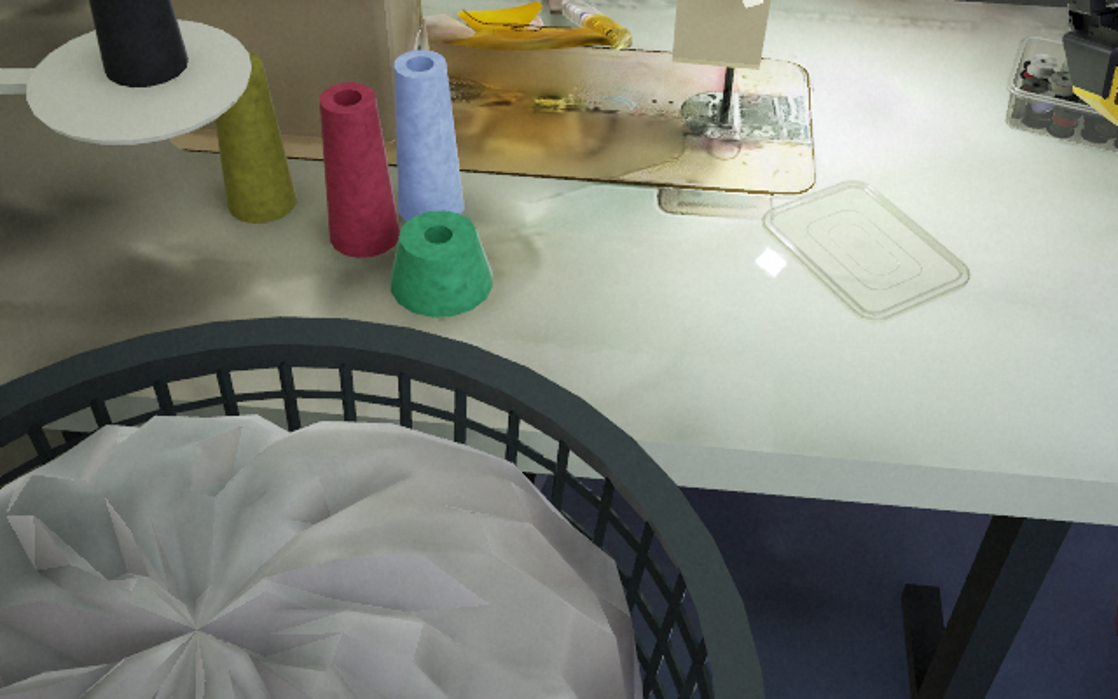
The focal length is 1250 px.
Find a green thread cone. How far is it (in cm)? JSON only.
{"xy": [442, 287], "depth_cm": 78.1}
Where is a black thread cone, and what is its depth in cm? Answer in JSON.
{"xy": [145, 32], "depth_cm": 63.3}
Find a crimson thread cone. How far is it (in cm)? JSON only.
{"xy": [353, 154], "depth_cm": 77.8}
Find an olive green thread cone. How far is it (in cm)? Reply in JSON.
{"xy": [240, 137], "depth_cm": 80.9}
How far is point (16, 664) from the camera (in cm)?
46.2
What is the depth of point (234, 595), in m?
0.47
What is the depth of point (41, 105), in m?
0.64
